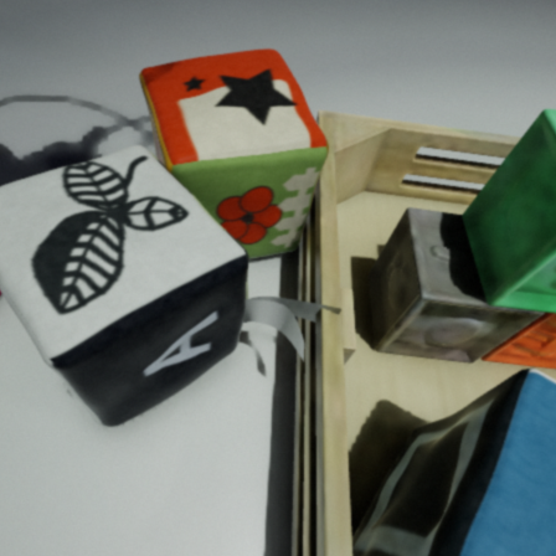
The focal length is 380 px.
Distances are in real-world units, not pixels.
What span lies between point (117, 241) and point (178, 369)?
61 mm

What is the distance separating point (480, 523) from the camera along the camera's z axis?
92 millimetres

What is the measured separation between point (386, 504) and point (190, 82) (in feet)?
0.681

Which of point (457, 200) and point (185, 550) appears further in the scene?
point (457, 200)

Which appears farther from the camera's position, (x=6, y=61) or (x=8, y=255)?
(x=6, y=61)

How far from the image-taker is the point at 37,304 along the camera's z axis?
110 millimetres

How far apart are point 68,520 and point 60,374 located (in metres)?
0.078

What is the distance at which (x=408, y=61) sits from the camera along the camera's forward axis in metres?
0.431

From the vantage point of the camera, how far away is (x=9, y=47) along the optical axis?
13.63 inches

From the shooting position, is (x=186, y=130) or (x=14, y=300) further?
(x=186, y=130)

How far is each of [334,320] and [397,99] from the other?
0.299 meters

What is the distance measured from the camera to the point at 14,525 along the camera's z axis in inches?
5.30

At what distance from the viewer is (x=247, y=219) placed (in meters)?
0.201

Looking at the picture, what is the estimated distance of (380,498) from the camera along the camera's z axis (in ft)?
0.486

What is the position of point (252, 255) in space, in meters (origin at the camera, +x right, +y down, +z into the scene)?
(-0.016, -0.012, 0.228)

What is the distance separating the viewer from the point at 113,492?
0.487ft

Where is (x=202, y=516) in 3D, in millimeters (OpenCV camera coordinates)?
(-32, 103, 149)
